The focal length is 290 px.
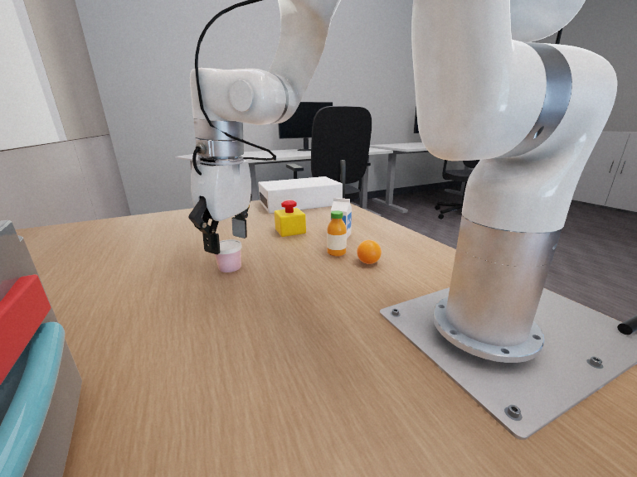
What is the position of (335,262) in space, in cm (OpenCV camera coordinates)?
(3.6, 5.0, 61.8)

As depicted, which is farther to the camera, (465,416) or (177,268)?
(177,268)

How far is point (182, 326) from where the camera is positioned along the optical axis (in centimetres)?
42.9

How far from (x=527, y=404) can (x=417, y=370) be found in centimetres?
10.7

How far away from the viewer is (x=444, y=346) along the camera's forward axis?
37.6 cm

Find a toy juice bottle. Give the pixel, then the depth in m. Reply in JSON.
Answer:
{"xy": [337, 238], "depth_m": 0.624}

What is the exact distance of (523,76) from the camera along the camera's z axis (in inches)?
8.50

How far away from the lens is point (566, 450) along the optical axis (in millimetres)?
261

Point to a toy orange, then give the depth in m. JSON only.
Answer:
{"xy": [367, 248], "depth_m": 0.584}

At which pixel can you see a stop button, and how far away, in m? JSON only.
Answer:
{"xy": [288, 218], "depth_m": 0.742}

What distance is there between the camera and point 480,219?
0.310 m

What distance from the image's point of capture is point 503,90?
214mm

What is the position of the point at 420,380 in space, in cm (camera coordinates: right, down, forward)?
(11.6, 16.1, 33.3)

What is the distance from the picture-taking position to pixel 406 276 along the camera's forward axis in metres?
0.557

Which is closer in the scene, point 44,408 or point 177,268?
point 44,408

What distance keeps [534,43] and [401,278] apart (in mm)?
387

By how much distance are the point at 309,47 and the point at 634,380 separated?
59.6 centimetres

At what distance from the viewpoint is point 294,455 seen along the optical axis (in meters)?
0.261

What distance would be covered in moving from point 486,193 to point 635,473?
26.2 cm

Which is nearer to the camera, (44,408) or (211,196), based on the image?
(44,408)
